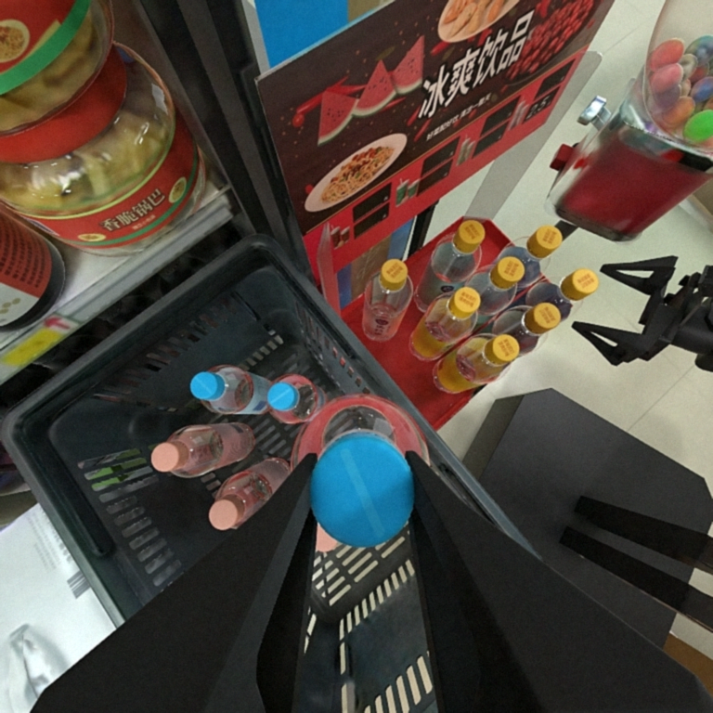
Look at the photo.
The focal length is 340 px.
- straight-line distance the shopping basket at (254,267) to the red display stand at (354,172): 16.3 cm
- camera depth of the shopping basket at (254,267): 37.2 cm
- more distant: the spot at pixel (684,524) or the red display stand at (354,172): the spot at pixel (684,524)
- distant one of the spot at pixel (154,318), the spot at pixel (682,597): the spot at pixel (682,597)
